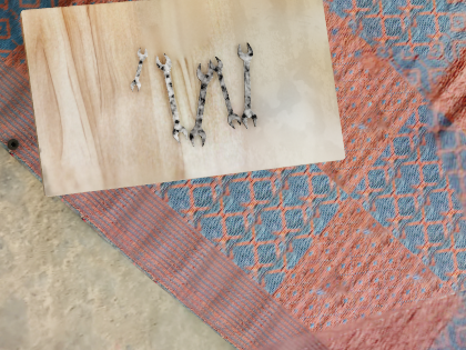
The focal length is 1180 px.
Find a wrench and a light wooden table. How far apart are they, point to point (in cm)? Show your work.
Wrench: at (221, 78), depth ≈ 243.1 cm
Light wooden table: at (82, 43), depth ≈ 236.6 cm
Difference in the image plane ≈ 28.8 cm
Depth difference = 243.1 − 236.6 = 6.5 cm
Distance = √(difference in the image plane² + depth difference²) = √(28.8² + 6.5²) = 29.5 cm
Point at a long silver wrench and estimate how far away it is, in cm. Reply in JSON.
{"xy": [195, 130], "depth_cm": 240.4}
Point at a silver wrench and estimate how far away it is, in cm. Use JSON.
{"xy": [247, 92], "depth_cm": 244.2}
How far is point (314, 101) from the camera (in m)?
2.484
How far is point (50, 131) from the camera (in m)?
2.334
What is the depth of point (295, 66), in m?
2.480
